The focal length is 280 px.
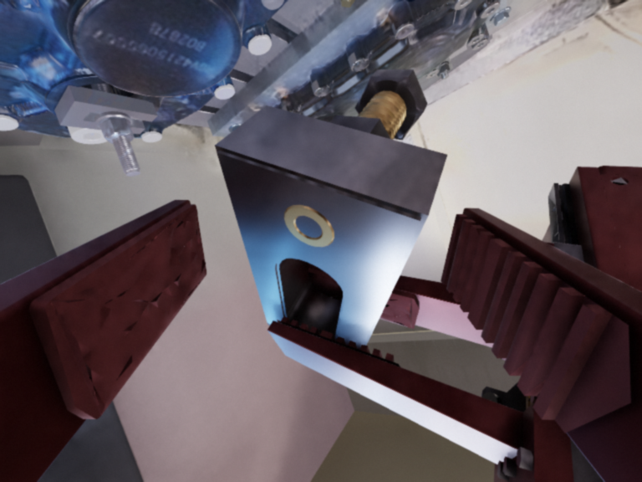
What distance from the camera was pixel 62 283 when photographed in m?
0.037

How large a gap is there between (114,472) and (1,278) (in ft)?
1.690

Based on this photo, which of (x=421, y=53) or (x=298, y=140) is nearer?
(x=298, y=140)

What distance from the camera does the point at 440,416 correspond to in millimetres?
72

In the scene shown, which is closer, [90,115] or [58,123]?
[90,115]

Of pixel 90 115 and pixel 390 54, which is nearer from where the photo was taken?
pixel 90 115

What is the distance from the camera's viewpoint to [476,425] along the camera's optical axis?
0.066 metres

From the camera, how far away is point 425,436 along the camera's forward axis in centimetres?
137.6

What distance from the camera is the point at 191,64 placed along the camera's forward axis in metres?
0.246

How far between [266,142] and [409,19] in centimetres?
41.7

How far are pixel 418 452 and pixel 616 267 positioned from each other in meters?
1.616

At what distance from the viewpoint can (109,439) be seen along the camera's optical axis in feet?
2.207

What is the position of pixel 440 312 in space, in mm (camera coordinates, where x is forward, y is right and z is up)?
(97, 41, -25)

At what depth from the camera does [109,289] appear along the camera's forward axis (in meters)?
0.043

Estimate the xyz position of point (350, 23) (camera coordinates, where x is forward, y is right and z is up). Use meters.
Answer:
(0.367, 0.039, 0.287)

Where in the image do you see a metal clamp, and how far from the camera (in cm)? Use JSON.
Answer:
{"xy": [345, 219], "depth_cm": 5.0}

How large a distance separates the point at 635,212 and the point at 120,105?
0.364m

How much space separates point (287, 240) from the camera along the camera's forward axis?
0.063 meters
